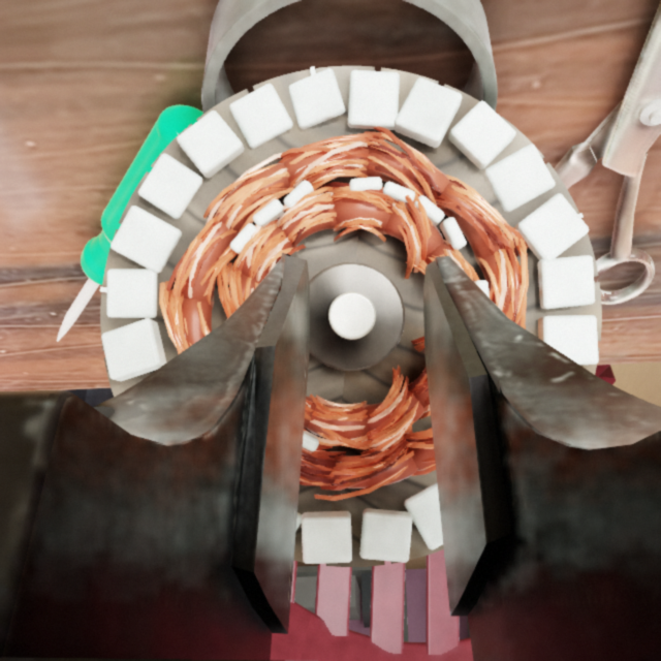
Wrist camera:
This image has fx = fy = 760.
deeper of point (270, 7) and the silver scissors at pixel (616, 138): the silver scissors at pixel (616, 138)
deeper of point (416, 291) and point (263, 370): point (416, 291)
deeper of point (553, 8) and point (67, 366): point (67, 366)
